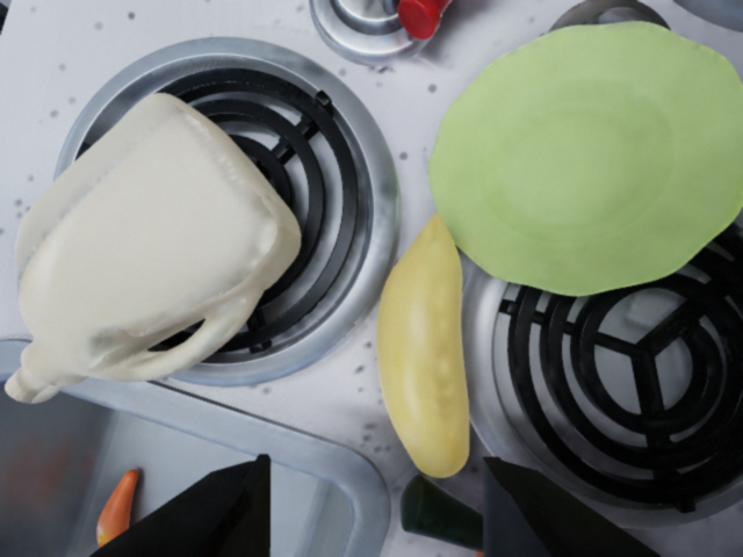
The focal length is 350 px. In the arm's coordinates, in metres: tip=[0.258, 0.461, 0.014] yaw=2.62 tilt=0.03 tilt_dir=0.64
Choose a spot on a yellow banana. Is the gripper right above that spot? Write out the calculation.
Yellow banana: pixel (410, 352)
Going straight down, the gripper lands at: (376, 411)
Error right in the picture ≈ 0.011 m
Error up in the picture ≈ 0.032 m
Picture right, in the arm's axes = (cos(yaw), sin(yaw)) = (cos(2.62), sin(2.62)) = (-0.867, 0.498)
Picture up, in the arm's axes = (-sin(yaw), cos(yaw)) = (-0.498, -0.867)
Move = error right · picture right + error up · picture up = 0.011 · (-0.867, 0.498) + 0.032 · (-0.498, -0.867) = (-0.025, -0.022) m
Goal = tip + move = (0.258, 0.461) + (-0.025, -0.022) = (0.233, 0.439) m
Length of the move = √((-0.025)² + (-0.022)²) = 0.033 m
Lined up (within 0.02 m)? 0.033 ≥ 0.02, so no
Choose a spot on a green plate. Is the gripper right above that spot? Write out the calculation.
Green plate: pixel (626, 110)
Going straight down, the gripper lands at: (376, 411)
Error right in the picture ≈ 0.088 m
Error up in the picture ≈ 0.114 m
Picture right, in the arm's axes = (cos(yaw), sin(yaw)) = (cos(2.62), sin(2.62)) = (-0.867, 0.498)
Picture up, in the arm's axes = (-sin(yaw), cos(yaw)) = (-0.498, -0.867)
Move = error right · picture right + error up · picture up = 0.088 · (-0.867, 0.498) + 0.114 · (-0.498, -0.867) = (-0.133, -0.055) m
Goal = tip + move = (0.258, 0.461) + (-0.133, -0.055) = (0.125, 0.406) m
Length of the move = √((-0.133)² + (-0.055)²) = 0.144 m
Lined up (within 0.02 m)? 0.144 ≥ 0.02, so no
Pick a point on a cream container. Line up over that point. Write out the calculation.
Cream container: pixel (141, 234)
Going straight down, the gripper lands at: (376, 411)
Error right in the picture ≈ -0.062 m
Error up in the picture ≈ 0.067 m
Picture right, in the arm's axes = (cos(yaw), sin(yaw)) = (cos(2.62), sin(2.62)) = (-0.867, 0.498)
Picture up, in the arm's axes = (-sin(yaw), cos(yaw)) = (-0.498, -0.867)
Move = error right · picture right + error up · picture up = -0.062 · (-0.867, 0.498) + 0.067 · (-0.498, -0.867) = (0.020, -0.089) m
Goal = tip + move = (0.258, 0.461) + (0.020, -0.089) = (0.278, 0.372) m
Length of the move = √(0.020² + (-0.089)²) = 0.091 m
Lined up before moving (within 0.02 m)? 0.091 ≥ 0.02, so no
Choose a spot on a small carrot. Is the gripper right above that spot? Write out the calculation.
Small carrot: pixel (110, 516)
Going straight down, the gripper lands at: (376, 411)
Error right in the picture ≈ -0.150 m
Error up in the picture ≈ -0.080 m
Picture right, in the arm's axes = (cos(yaw), sin(yaw)) = (cos(2.62), sin(2.62)) = (-0.867, 0.498)
Picture up, in the arm's axes = (-sin(yaw), cos(yaw)) = (-0.498, -0.867)
Move = error right · picture right + error up · picture up = -0.150 · (-0.867, 0.498) + (-0.080) · (-0.498, -0.867) = (0.170, -0.005) m
Goal = tip + move = (0.258, 0.461) + (0.170, -0.005) = (0.428, 0.456) m
Length of the move = √(0.170² + (-0.005)²) = 0.170 m
Lined up (within 0.02 m)? 0.170 ≥ 0.02, so no
